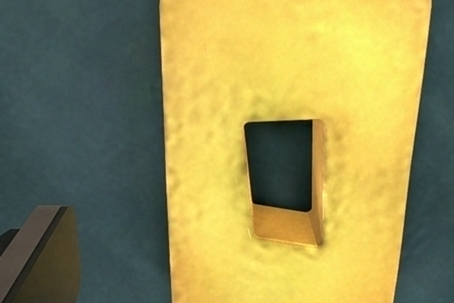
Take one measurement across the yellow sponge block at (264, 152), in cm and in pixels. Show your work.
True size: about 6.9 cm
Endpoints: (165, 153), (412, 152)
Size in the image = sqrt((412 - 165)^2 + (153 - 152)^2) = 247 px
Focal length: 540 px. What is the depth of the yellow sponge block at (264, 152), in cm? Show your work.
Distance from the camera = focal length * true size / size in the image = 540 * 6.9 / 247 = 15.1 cm
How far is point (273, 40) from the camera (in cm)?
14.1
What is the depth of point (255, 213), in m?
0.176
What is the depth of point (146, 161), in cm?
18.0
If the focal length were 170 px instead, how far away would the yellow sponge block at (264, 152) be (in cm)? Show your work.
Distance from the camera = focal length * true size / size in the image = 170 * 6.9 / 247 = 4.7 cm
